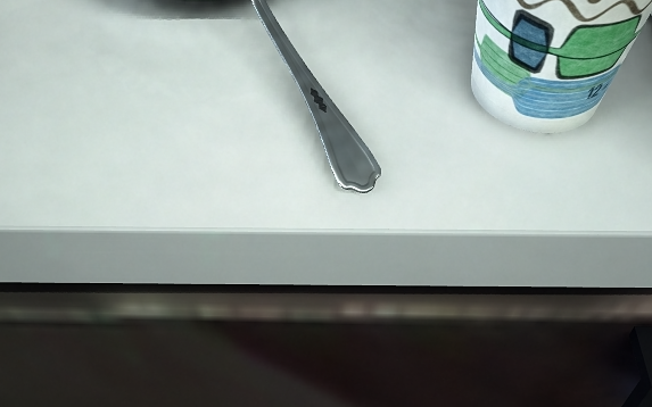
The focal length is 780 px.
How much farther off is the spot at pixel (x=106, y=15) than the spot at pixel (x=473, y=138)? about 5.2 cm
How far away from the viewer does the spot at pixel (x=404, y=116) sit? about 34.8 cm
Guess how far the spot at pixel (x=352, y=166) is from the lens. about 31.8 cm
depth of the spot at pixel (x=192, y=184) about 31.9 cm
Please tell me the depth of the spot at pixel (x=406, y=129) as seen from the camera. about 34.3 cm
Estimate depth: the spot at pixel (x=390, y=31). about 38.8 cm
